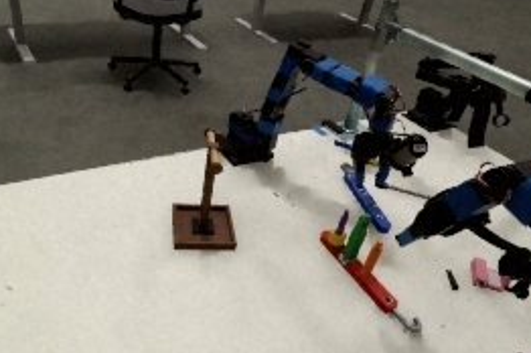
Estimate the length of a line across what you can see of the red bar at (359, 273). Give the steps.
Physical size ≈ 20.9 cm
Edges: (320, 234), (418, 332)
Size in the image = √((418 - 320)² + (332 - 234)²) = 139 px
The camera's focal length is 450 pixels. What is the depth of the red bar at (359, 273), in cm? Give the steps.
Distance from the camera = focal length × physical size / size in the image = 450 × 20.9 / 139 = 67.7 cm
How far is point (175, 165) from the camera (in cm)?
89.3
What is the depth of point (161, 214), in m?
0.771
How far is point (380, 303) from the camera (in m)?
0.650
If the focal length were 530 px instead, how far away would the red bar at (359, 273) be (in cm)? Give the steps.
Distance from the camera = focal length × physical size / size in the image = 530 × 20.9 / 139 = 79.7 cm
